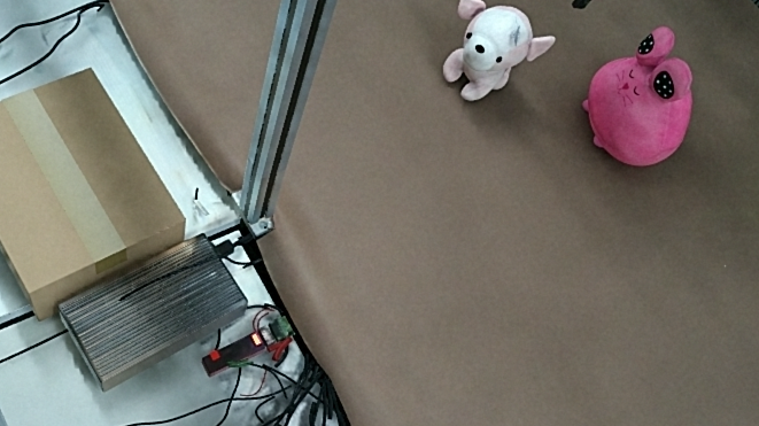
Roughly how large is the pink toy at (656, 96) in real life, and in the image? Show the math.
Physical size ≈ 20.1 cm
Endpoints: (593, 140), (691, 72)
Size in the image = √((691 - 593)² + (140 - 72)²) = 119 px
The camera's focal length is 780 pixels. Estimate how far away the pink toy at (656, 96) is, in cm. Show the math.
Distance = focal length × physical size / size in the image = 780 × 20.1 / 119 = 131.7 cm
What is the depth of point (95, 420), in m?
1.05
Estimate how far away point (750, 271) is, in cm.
130.7
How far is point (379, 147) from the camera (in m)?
1.29
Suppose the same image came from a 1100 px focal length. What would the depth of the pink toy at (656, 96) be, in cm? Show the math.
Distance = focal length × physical size / size in the image = 1100 × 20.1 / 119 = 185.8 cm
